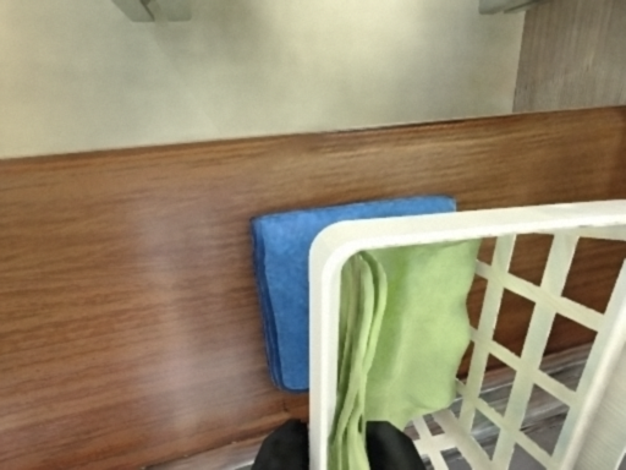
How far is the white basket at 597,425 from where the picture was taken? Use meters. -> 0.110
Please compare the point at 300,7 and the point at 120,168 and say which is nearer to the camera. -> point at 120,168
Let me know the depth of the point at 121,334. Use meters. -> 0.156
